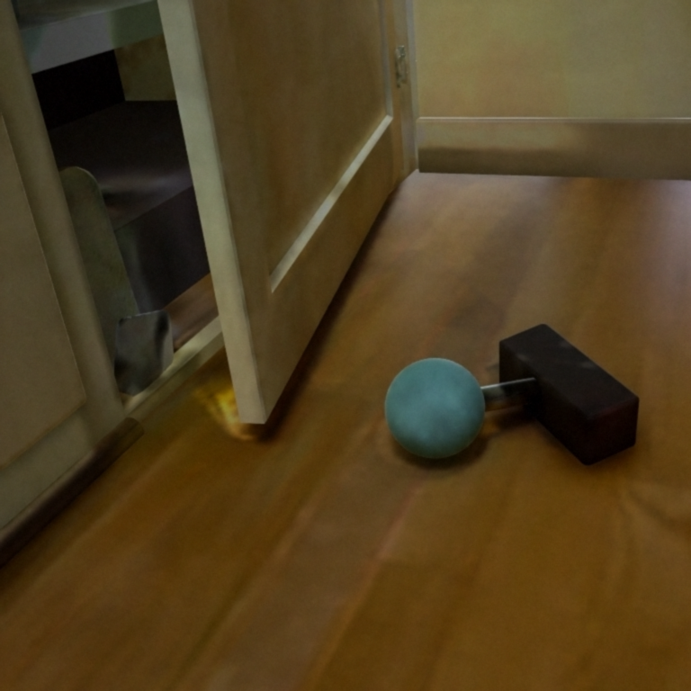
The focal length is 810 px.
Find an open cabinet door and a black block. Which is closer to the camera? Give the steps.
Open cabinet door: at (267, 156), depth ≈ 53.8 cm
Black block: at (573, 399), depth ≈ 48.6 cm
Comparison: 48.6 < 53.8
Answer: black block
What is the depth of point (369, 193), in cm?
81.1
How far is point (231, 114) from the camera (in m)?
0.461
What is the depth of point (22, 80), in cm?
44.8
